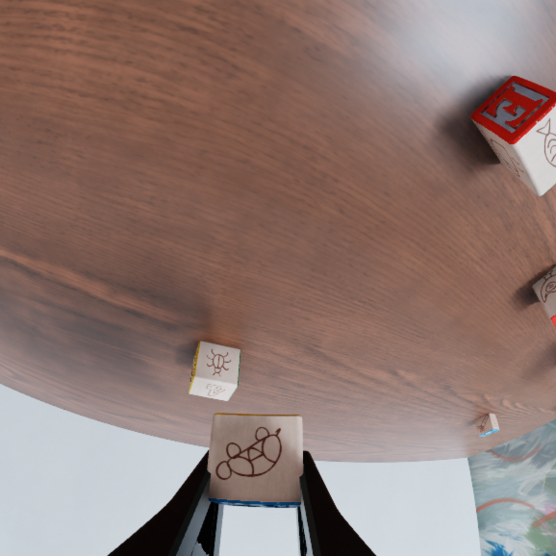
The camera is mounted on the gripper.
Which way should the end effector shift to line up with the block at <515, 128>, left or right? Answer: right
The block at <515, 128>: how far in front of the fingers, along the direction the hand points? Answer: roughly 2.0 centimeters
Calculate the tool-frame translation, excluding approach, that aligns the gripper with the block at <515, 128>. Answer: 8.6 centimeters to the right, 12.1 centimeters up
